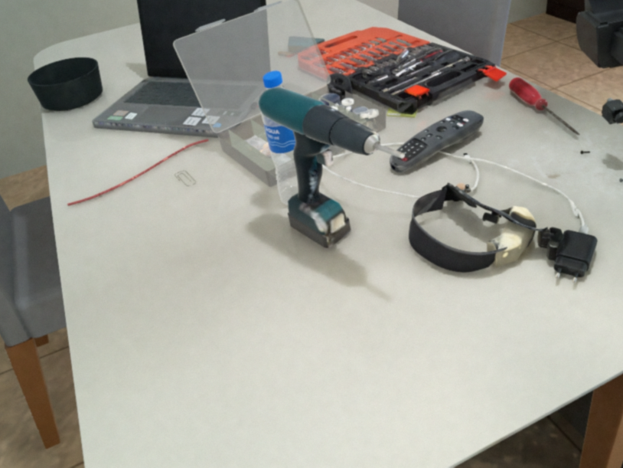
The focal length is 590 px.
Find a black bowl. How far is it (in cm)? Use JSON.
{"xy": [63, 76], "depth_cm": 141.4}
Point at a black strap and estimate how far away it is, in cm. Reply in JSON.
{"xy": [464, 260], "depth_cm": 74.9}
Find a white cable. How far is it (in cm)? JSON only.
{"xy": [575, 214], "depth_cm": 82.8}
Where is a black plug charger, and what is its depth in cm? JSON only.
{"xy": [573, 247], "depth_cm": 74.7}
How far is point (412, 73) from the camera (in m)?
1.220
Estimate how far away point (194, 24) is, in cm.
130.7
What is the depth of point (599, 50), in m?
1.085
